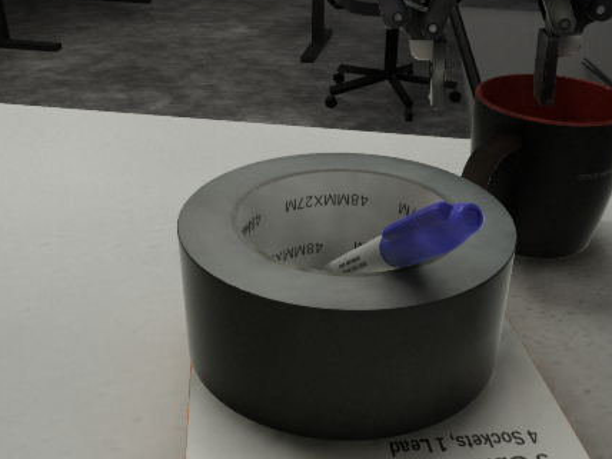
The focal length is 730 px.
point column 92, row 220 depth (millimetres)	449
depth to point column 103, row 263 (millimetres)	405
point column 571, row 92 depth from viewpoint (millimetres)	433
